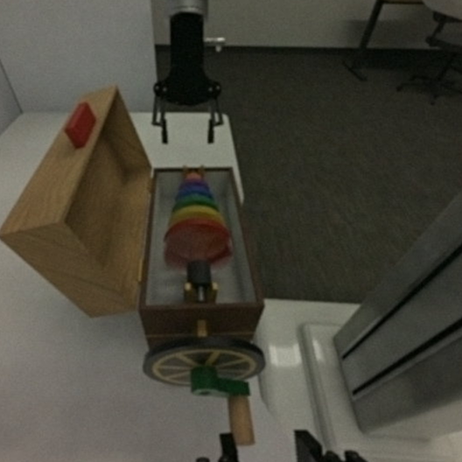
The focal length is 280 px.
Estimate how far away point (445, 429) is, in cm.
52.4
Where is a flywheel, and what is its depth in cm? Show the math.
Location: (178, 367)
Edge pixels: (142, 367), (264, 353)
Size in the image = sqrt((264 - 142)**2 + (367 - 353)**2) = 123 px
True size ~ 9.1 cm
Depth = focal length * true size / size in the image = 280 * 9.1 / 123 = 20.7 cm
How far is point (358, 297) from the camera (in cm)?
124.2
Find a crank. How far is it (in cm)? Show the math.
Location: (236, 415)
Edge pixels: (201, 365), (252, 425)
Size in the image = sqrt((252 - 201)**2 + (425 - 365)**2) = 79 px
True size ~ 5.5 cm
Depth = focal length * true size / size in the image = 280 * 5.5 / 79 = 19.5 cm
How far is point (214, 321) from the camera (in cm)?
24.2
